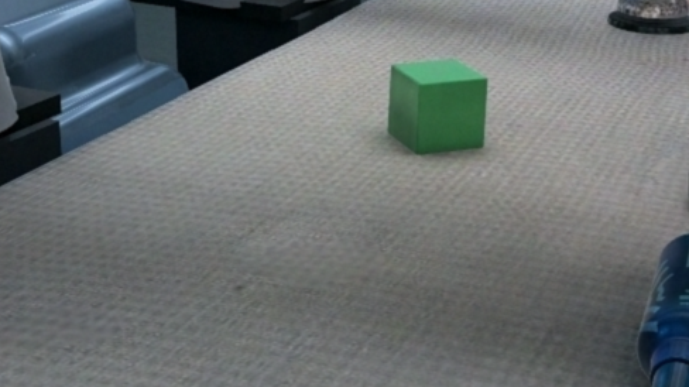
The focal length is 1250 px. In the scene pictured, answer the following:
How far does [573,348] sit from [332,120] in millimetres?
362

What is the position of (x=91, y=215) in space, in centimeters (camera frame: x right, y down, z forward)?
(-14.7, 1.3, 72.9)

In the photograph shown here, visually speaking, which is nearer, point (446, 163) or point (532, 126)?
point (446, 163)

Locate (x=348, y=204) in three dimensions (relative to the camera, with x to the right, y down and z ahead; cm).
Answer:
(0.2, 0.6, 75.1)

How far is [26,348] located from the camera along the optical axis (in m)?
0.579

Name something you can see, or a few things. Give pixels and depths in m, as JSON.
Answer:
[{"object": "green cube block", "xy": [444, 120], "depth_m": 0.832}]

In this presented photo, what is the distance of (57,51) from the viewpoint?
106.5 cm

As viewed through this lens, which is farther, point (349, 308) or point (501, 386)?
point (349, 308)

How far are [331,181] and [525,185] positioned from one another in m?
0.123

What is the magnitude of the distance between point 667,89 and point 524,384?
50.3 centimetres

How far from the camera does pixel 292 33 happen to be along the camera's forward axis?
1.209 meters

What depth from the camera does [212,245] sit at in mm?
691

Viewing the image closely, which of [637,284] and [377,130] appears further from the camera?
[377,130]

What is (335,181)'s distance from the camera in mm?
786

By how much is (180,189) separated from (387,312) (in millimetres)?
205

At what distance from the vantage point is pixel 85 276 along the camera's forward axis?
0.652m

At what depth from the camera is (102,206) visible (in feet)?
2.434

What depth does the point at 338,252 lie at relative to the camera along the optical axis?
0.684 metres
